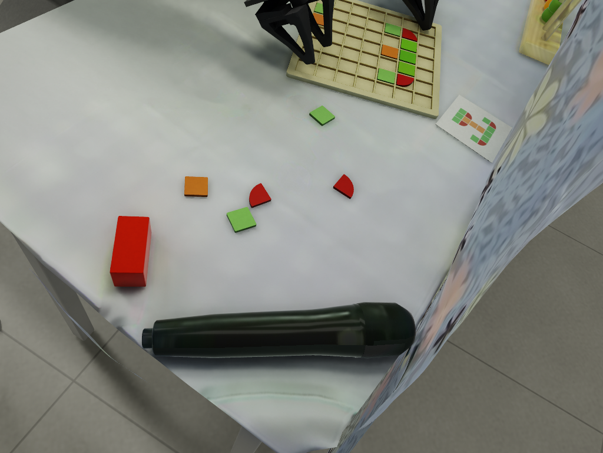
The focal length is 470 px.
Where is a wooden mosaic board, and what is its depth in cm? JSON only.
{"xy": [352, 40], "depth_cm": 71.4}
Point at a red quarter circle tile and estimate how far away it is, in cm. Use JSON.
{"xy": [344, 186], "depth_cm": 55.6}
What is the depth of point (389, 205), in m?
0.559
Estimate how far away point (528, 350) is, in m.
1.334
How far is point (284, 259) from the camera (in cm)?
49.3
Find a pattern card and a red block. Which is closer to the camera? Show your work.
Pattern card: at (486, 126), depth ≈ 66.7 cm
Red block: at (135, 234), depth ≈ 44.2 cm
Comparison: 44.2 < 66.7
Closer to the camera: red block
